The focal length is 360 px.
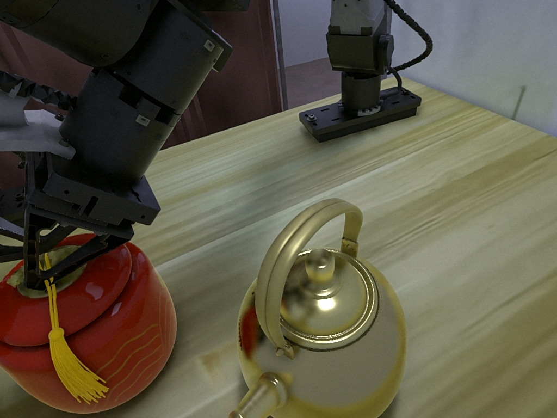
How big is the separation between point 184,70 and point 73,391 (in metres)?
0.23

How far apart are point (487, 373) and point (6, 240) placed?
1.878 ft

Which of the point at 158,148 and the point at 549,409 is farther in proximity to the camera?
the point at 549,409

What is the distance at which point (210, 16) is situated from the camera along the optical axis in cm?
143.5

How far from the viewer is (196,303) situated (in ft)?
1.21

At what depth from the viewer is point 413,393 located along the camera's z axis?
0.929 ft

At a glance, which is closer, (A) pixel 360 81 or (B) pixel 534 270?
(B) pixel 534 270

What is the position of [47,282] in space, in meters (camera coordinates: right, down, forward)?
(-0.160, 0.051, 0.248)

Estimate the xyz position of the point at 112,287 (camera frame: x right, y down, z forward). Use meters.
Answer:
(-0.119, 0.056, 0.258)

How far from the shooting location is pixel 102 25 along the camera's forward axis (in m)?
0.16

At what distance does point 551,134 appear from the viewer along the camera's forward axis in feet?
1.79

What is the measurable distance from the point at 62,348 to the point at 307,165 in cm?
38.7

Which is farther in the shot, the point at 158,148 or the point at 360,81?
the point at 360,81

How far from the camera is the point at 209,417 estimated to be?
286 millimetres

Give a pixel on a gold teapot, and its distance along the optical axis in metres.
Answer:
(326, 374), 0.210 metres

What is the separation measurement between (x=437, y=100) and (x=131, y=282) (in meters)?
0.60

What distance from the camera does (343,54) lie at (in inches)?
20.02

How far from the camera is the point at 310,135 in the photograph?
23.66 inches
